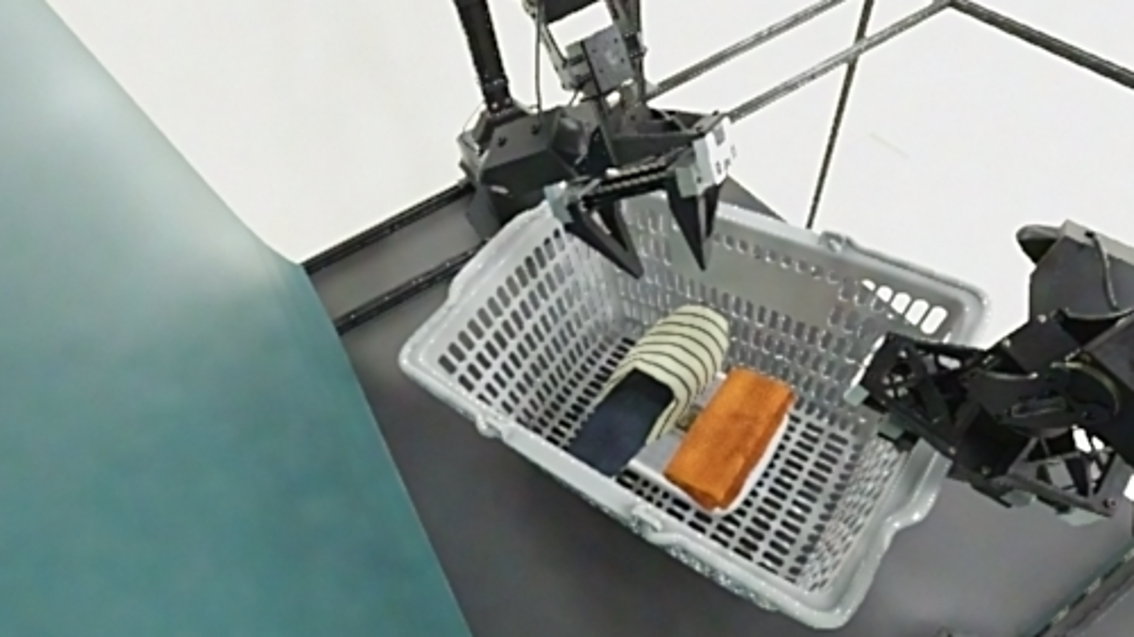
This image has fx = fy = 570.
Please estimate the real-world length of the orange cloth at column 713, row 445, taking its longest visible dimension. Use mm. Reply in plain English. Probably 156 mm.
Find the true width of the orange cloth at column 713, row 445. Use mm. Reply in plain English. About 78 mm.
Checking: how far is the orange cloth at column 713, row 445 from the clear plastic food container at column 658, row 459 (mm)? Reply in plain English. Around 65 mm, point to point.
